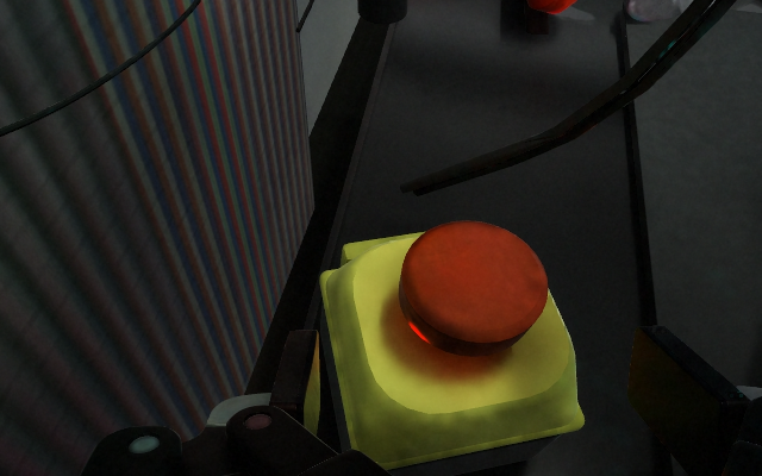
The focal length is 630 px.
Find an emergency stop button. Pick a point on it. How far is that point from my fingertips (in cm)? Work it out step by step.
Where the fingertips would meet: at (469, 342), depth ≈ 17.0 cm
Emergency stop button: at (469, 395), depth ≈ 19.0 cm
Ahead = object depth − fingertip depth = 19.0 − 17.0 = 2.0 cm
Right of the fingertips ≈ 0.3 cm
Down from the fingertips ≈ 1.9 cm
Total distance = √(ahead² + right² + down²) = √(2.0² + 0.3² + 1.9²) = 2.8 cm
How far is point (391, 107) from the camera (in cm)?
37.5
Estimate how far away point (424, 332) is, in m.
0.184
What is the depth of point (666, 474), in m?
0.243
